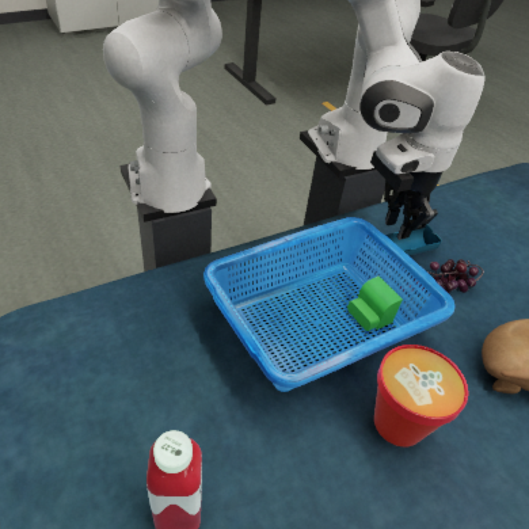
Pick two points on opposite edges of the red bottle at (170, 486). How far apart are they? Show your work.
Real size ~ 6.0 cm
Edge pixels: (146, 486), (202, 486)
Apparent size = 202 - 146 = 56 px
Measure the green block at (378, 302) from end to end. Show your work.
Real size ~ 8.3 cm
Edge pixels: (358, 322), (392, 289)
Apparent size = sqrt((392 - 358)**2 + (322 - 289)**2) = 47 px
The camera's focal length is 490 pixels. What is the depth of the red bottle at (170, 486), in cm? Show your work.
Depth = focal length * real size / apparent size = 490 * 6.0 / 56 = 52.5 cm
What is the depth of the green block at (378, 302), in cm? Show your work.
Depth = focal length * real size / apparent size = 490 * 8.3 / 47 = 86.5 cm
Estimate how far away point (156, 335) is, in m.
0.840
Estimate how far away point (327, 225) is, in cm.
91.6
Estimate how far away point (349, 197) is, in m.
1.266
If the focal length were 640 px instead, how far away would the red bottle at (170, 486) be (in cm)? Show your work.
Depth = focal length * real size / apparent size = 640 * 6.0 / 56 = 68.6 cm
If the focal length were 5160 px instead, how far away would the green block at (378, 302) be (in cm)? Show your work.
Depth = focal length * real size / apparent size = 5160 * 8.3 / 47 = 911.2 cm
